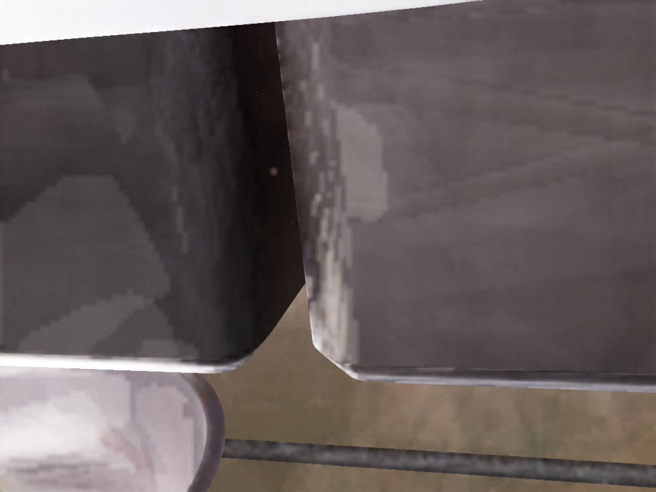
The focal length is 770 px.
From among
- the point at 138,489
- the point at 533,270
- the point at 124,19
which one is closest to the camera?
the point at 124,19

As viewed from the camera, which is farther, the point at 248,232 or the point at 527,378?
the point at 248,232

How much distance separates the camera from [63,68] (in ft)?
1.07

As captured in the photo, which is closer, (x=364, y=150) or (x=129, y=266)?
(x=364, y=150)

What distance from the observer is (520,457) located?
0.90m

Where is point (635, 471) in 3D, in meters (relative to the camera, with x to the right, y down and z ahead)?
(0.340, 0.250, 0.855)

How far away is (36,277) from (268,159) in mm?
124

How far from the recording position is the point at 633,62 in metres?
0.27

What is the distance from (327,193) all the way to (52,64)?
0.425ft

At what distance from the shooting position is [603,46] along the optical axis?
27.3 cm

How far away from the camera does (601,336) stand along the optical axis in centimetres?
31.0

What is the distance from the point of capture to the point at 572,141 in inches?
11.30

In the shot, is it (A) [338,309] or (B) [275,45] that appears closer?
(A) [338,309]

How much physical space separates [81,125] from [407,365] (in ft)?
0.57

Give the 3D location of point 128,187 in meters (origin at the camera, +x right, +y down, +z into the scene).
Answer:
(-0.088, -0.026, 0.339)

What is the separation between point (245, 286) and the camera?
358mm

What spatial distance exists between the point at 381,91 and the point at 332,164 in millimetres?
36

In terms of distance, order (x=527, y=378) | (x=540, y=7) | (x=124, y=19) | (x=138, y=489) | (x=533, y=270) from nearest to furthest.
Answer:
1. (x=124, y=19)
2. (x=540, y=7)
3. (x=533, y=270)
4. (x=527, y=378)
5. (x=138, y=489)

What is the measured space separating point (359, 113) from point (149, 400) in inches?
16.76

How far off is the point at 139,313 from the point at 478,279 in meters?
0.16

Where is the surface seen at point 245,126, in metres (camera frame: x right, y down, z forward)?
(-0.037, -0.054, 0.347)

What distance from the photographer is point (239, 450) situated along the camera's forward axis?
978 mm

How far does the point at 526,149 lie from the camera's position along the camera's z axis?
0.29m
